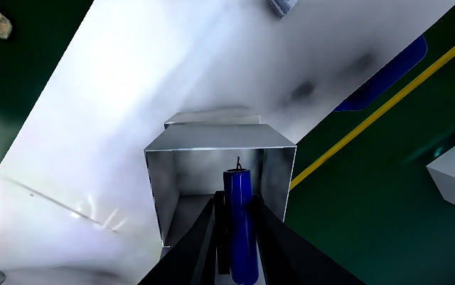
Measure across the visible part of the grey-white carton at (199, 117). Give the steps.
True size ≈ 10.4 cm
Edge pixels: (166, 120), (260, 114)
Apparent size = √((260 − 166)² + (120 − 114)²) = 94 px
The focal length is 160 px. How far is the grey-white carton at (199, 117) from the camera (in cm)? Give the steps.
Distance = focal length × true size / apparent size = 160 × 10.4 / 94 = 17.7 cm
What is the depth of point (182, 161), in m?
0.174
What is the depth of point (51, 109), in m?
0.207
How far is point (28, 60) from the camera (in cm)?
19.8
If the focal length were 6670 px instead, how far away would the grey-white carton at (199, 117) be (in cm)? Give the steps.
Distance = focal length × true size / apparent size = 6670 × 10.4 / 94 = 738.0 cm
